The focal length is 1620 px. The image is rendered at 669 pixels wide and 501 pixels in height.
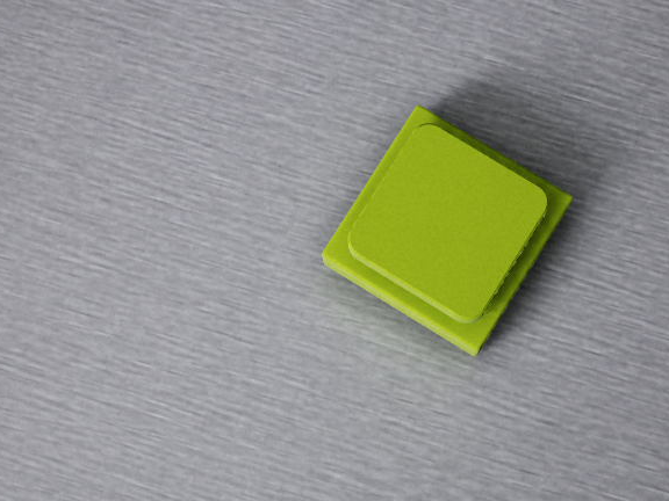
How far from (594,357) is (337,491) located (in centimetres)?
5.0

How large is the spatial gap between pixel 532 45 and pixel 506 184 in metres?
0.033

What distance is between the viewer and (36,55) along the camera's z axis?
0.295 meters

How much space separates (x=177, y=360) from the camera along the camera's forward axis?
0.284 m

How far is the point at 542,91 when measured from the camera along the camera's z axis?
0.954ft

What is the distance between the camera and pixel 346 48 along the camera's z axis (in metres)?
0.293

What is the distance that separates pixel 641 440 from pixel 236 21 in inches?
4.10

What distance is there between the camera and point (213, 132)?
0.291m

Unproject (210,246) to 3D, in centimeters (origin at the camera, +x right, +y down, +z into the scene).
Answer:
(-2.2, -0.1, 28.8)

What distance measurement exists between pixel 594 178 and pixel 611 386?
37 mm

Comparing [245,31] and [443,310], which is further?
[245,31]

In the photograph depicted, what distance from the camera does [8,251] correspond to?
289 millimetres

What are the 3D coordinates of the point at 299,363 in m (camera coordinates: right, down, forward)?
(-0.006, 0.020, 0.283)

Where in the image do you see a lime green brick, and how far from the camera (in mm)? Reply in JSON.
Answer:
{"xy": [436, 233], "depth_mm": 272}

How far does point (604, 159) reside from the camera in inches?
11.34

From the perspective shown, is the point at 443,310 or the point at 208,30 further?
the point at 208,30

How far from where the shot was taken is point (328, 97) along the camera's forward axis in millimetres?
292
